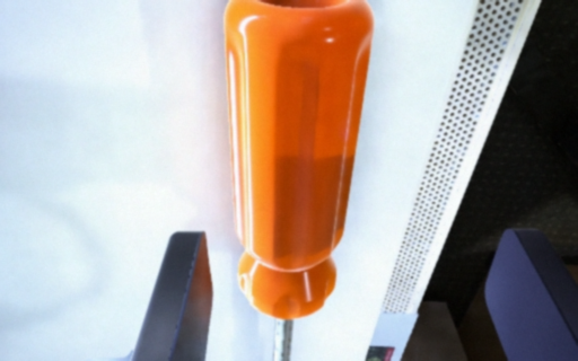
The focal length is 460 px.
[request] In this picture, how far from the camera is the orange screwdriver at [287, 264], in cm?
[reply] 11.6 cm.
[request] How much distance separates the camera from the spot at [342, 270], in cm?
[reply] 15.8 cm.
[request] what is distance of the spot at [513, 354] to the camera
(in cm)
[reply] 8.8 cm.
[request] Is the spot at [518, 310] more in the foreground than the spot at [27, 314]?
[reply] Yep.
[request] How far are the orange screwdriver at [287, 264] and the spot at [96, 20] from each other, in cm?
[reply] 7.5 cm.
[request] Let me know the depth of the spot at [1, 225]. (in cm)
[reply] 14.4 cm.
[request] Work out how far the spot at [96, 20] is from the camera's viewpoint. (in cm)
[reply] 10.8 cm.
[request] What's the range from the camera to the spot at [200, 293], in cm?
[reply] 8.7 cm.
